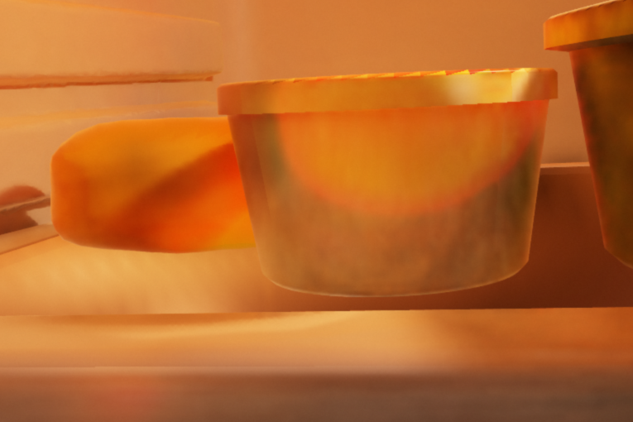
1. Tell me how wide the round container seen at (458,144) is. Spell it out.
forty-eight millimetres
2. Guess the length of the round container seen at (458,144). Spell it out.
sixty-seven millimetres
